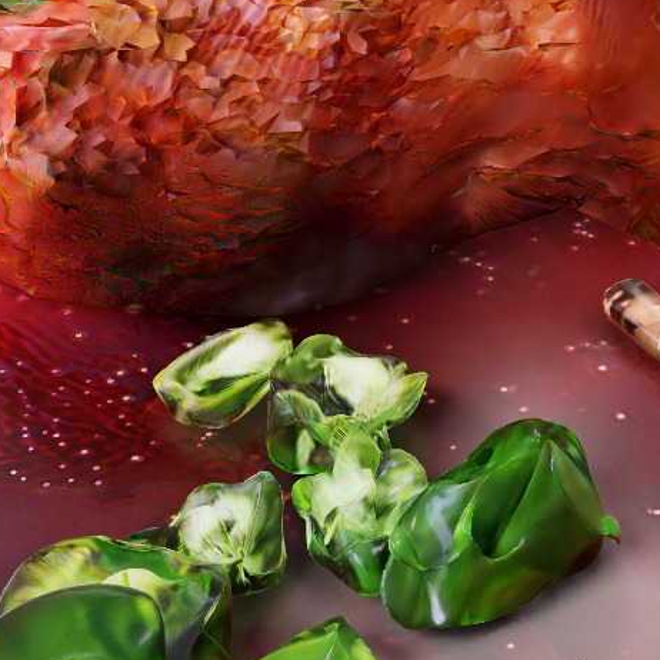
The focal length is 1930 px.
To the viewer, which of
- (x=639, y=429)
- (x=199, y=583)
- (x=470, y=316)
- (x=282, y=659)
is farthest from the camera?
(x=470, y=316)

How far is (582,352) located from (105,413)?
0.255 m

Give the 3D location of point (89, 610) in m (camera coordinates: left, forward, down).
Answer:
(0.094, 0.754, 0.110)

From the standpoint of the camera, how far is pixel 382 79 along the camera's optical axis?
41.43 inches

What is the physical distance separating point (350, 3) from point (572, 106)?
6.18 inches

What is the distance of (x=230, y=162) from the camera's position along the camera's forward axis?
102.4 centimetres

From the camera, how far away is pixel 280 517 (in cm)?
87.3

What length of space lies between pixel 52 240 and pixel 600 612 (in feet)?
1.299

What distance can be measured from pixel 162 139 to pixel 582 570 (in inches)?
13.07

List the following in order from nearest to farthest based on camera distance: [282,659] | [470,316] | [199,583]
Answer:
[282,659]
[199,583]
[470,316]

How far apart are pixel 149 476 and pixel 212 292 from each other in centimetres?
15.6

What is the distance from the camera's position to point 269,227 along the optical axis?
1058mm

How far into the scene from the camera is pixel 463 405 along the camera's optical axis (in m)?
0.995

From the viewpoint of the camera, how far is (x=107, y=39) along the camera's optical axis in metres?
1.032

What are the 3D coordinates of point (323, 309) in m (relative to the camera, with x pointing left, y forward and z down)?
(0.004, 1.092, -0.012)

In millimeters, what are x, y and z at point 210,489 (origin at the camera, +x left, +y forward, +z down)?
(56, 907, 75)

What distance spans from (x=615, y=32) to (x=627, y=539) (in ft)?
1.194

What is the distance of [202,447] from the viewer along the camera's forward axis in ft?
3.243

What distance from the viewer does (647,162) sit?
1171 millimetres

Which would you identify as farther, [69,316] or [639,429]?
[69,316]

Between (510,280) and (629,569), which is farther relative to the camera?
(510,280)

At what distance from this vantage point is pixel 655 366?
1006 mm
